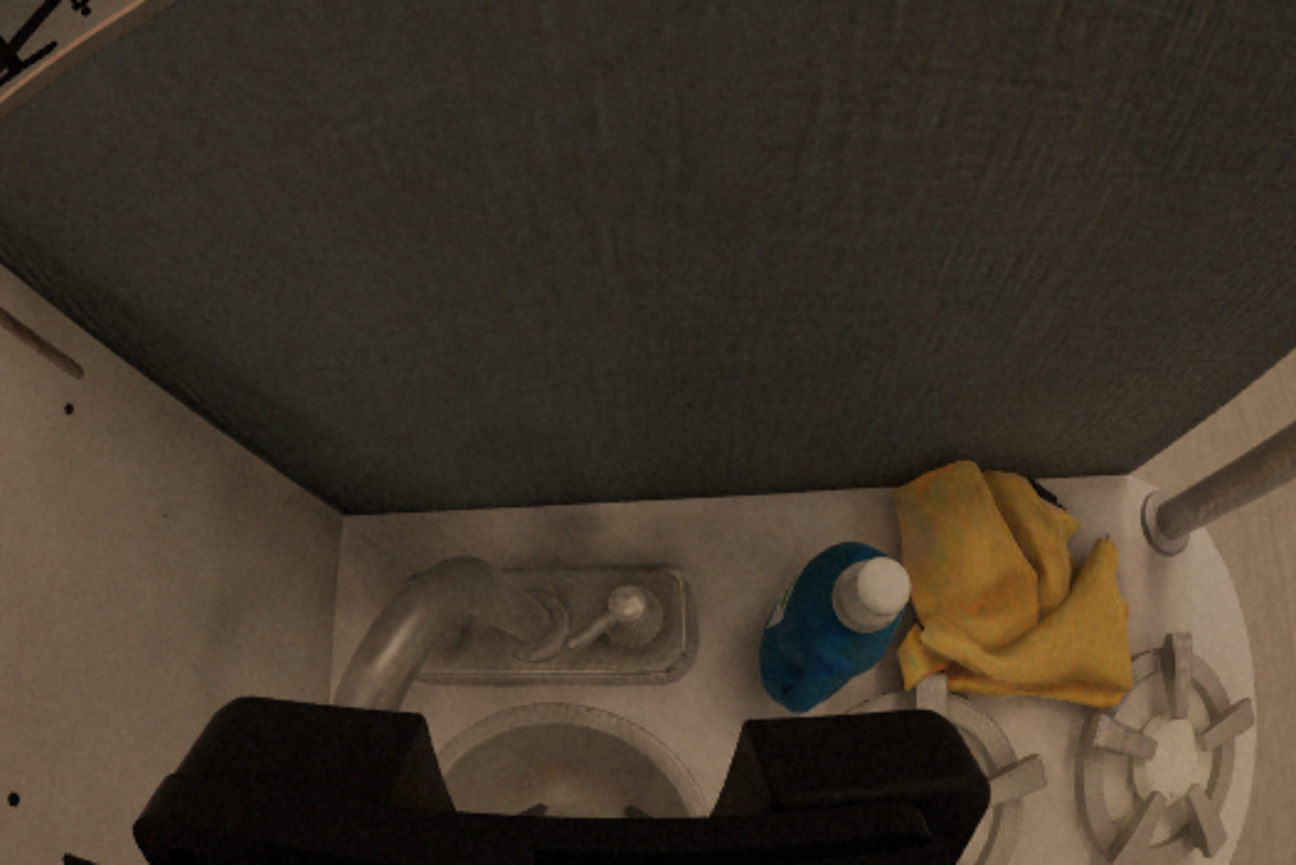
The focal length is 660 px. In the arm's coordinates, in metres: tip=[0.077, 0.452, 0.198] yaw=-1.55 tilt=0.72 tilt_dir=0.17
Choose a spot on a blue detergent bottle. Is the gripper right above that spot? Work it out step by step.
Blue detergent bottle: pixel (819, 646)
Going straight down, the gripper lands at: (633, 763)
Error right in the image ≈ 0.073 m
Error up in the image ≈ 0.049 m
Image right, in the arm's axes = (cos(yaw), sin(yaw)) = (cos(-1.55), sin(-1.55)) = (0.021, -1.000)
Image up, in the arm's axes = (-sin(yaw), cos(yaw)) = (1.000, 0.021)
Move = error right · image right + error up · image up = 0.073 · (0.021, -1.000) + 0.049 · (1.000, 0.021) = (0.051, -0.072) m
Goal = tip + move = (0.077, 0.452) + (0.051, -0.072) = (0.128, 0.380) m
Distance to move = √(0.051² + (-0.072)²) = 0.088 m
Lined up (within 0.02 m)? 0.088 ≥ 0.02, so no
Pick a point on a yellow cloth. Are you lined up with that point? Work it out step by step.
Yellow cloth: pixel (974, 563)
Going straight down, the gripper lands at: (633, 763)
Error right in the image ≈ 0.169 m
Error up in the image ≈ 0.091 m
Image right, in the arm's axes = (cos(yaw), sin(yaw)) = (cos(-1.55), sin(-1.55)) = (0.021, -1.000)
Image up, in the arm's axes = (-sin(yaw), cos(yaw)) = (1.000, 0.021)
Move = error right · image right + error up · image up = 0.169 · (0.021, -1.000) + 0.091 · (1.000, 0.021) = (0.095, -0.167) m
Goal = tip + move = (0.077, 0.452) + (0.095, -0.167) = (0.172, 0.285) m
Distance to move = √(0.095² + (-0.167)²) = 0.192 m
Lined up (within 0.02 m)? 0.192 ≥ 0.02, so no
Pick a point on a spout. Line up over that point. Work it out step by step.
Spout: pixel (457, 590)
Going straight down, the gripper lands at: (633, 763)
Error right in the image ≈ -0.043 m
Error up in the image ≈ 0.063 m
Image right, in the arm's axes = (cos(yaw), sin(yaw)) = (cos(-1.55), sin(-1.55)) = (0.021, -1.000)
Image up, in the arm's axes = (-sin(yaw), cos(yaw)) = (1.000, 0.021)
Move = error right · image right + error up · image up = -0.043 · (0.021, -1.000) + 0.063 · (1.000, 0.021) = (0.062, 0.044) m
Goal = tip + move = (0.077, 0.452) + (0.062, 0.044) = (0.139, 0.496) m
Distance to move = √(0.062² + 0.044²) = 0.076 m
Already lined up (within 0.02 m)? 0.076 ≥ 0.02, so no
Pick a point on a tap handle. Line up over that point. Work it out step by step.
Tap handle: pixel (627, 619)
Going straight down, the gripper lands at: (633, 763)
Error right in the image ≈ 0.001 m
Error up in the image ≈ 0.066 m
Image right, in the arm's axes = (cos(yaw), sin(yaw)) = (cos(-1.55), sin(-1.55)) = (0.021, -1.000)
Image up, in the arm's axes = (-sin(yaw), cos(yaw)) = (1.000, 0.021)
Move = error right · image right + error up · image up = 0.001 · (0.021, -1.000) + 0.066 · (1.000, 0.021) = (0.066, 0.000) m
Goal = tip + move = (0.077, 0.452) + (0.066, 0.000) = (0.143, 0.452) m
Distance to move = √(0.066² + 0.000²) = 0.066 m
Already lined up (within 0.02 m)? 0.066 ≥ 0.02, so no
